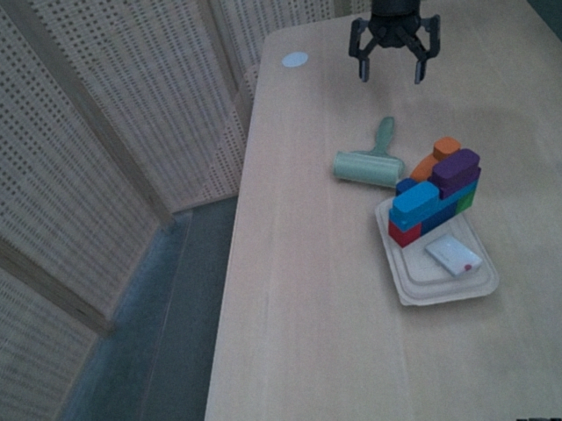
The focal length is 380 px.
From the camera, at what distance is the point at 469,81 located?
826 mm

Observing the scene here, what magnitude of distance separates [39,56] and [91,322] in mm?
911

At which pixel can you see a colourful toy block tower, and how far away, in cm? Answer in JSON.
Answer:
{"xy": [433, 196], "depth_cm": 49.5}

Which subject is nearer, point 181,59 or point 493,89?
point 493,89

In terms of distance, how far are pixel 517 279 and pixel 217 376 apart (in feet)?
1.452

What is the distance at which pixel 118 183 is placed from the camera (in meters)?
1.431

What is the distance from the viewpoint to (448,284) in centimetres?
50.7

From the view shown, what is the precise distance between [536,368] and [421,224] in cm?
21.6

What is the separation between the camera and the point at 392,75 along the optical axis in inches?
35.19

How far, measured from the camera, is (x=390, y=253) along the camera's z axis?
55.8 cm

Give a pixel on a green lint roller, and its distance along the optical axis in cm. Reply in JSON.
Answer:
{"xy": [363, 168], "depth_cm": 67.0}

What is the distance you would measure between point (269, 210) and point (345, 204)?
0.461 ft

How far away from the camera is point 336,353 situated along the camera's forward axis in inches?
20.74

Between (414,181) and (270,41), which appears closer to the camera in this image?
(414,181)

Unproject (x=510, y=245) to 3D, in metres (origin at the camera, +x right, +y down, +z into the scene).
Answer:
(0.341, 0.051, 0.574)

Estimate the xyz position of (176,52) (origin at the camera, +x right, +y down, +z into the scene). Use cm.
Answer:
(-33.7, -51.3, 123.7)

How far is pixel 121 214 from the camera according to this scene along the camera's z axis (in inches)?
57.74

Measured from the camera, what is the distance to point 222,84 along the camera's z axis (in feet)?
4.497

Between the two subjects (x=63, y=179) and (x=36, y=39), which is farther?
(x=63, y=179)
